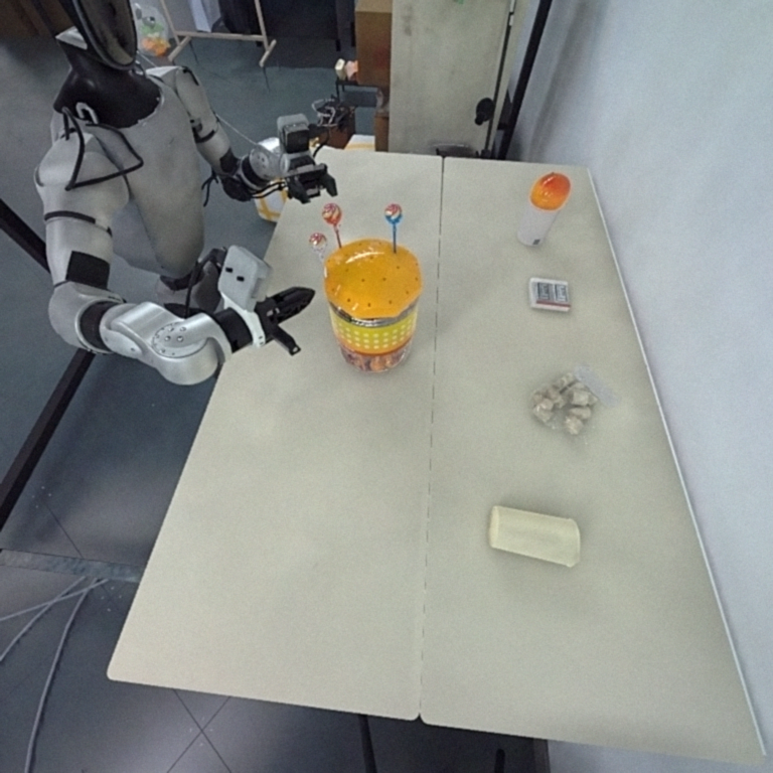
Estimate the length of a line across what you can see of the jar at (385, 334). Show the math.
True span ≈ 12.8 cm
Endpoints: (337, 338), (413, 333)
Span in pixels = √((413 − 337)² + (338 − 333)²) = 76 px
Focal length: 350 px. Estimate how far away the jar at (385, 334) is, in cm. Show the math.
Depth = focal length × true span ÷ span in pixels = 350 × 12.8 ÷ 76 = 58.9 cm
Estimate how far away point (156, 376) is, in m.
1.575
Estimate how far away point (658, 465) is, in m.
0.590
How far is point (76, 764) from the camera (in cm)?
98.4
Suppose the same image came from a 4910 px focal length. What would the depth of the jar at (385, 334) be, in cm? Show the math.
Depth = focal length × true span ÷ span in pixels = 4910 × 12.8 ÷ 76 = 826.9 cm
